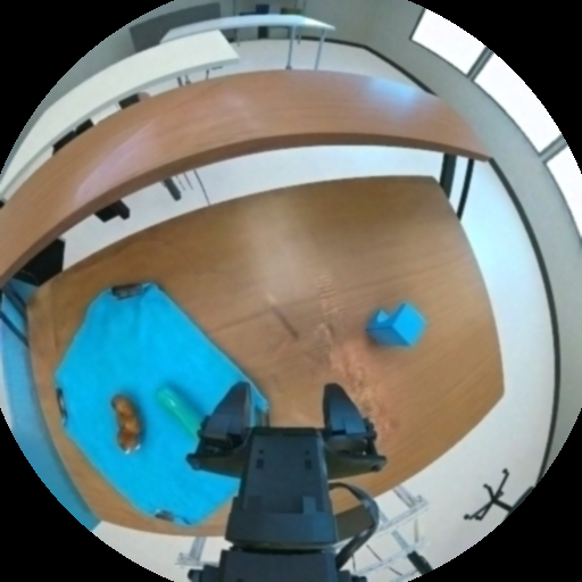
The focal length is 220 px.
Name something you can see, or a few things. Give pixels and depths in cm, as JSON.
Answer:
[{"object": "blue arch block", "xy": [383, 332], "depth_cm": 19.7}, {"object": "green toy cucumber", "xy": [191, 421], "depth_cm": 17.2}]

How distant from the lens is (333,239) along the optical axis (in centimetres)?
25.3

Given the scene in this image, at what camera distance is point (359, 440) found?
0.082 m

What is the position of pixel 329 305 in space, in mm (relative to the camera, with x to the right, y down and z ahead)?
(42, 16, 235)

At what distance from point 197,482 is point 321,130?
14.91 inches

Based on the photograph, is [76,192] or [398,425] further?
[398,425]

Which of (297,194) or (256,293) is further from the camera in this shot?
(297,194)

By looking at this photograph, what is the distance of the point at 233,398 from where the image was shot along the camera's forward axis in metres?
0.117

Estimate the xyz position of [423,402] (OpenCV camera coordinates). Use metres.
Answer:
(0.174, 0.147, 0.220)

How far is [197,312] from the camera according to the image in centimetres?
21.9

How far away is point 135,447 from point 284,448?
228 millimetres

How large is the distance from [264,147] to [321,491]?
0.186 m

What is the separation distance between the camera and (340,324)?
0.761 ft

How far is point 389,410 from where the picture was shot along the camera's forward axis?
21.5 centimetres

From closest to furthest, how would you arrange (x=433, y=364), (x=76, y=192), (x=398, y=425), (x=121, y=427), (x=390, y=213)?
1. (x=76, y=192)
2. (x=121, y=427)
3. (x=398, y=425)
4. (x=433, y=364)
5. (x=390, y=213)

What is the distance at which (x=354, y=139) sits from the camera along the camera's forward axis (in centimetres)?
13.8

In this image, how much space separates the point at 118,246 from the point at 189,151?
7.95 inches

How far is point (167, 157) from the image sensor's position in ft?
0.364
